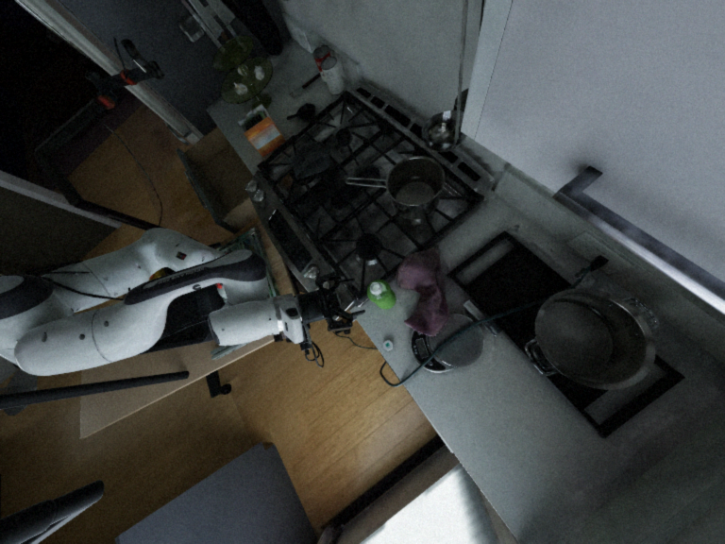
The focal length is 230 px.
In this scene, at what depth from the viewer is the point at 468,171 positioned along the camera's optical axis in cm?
74.1

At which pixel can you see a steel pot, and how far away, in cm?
[565,332], 58.5 cm

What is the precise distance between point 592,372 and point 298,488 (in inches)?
69.27

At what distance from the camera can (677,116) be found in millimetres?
133

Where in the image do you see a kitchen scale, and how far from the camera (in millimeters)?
(452, 350), 625 millimeters

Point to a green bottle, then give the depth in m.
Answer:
(384, 299), 0.590 m

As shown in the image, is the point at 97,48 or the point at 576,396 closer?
the point at 576,396

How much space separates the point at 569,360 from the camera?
56.7 cm

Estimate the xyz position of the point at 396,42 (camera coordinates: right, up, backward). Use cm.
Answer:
(10.5, 71.7, -70.6)

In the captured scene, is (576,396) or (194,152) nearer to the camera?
(576,396)

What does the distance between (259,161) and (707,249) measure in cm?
127.0

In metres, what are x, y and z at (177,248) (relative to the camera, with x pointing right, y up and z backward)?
(-0.533, 0.066, -0.651)

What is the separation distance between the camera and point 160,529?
877 mm

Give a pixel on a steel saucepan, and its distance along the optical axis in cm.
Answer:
[406, 184], 78.5 cm

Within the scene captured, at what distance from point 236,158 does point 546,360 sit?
173.8cm

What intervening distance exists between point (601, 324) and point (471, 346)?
12.57 inches

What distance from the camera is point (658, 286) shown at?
52.6cm

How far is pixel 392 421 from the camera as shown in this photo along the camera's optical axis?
1436 mm

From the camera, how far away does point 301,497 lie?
1.443m

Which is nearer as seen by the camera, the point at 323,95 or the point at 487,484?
the point at 487,484

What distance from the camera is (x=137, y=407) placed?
3.360ft
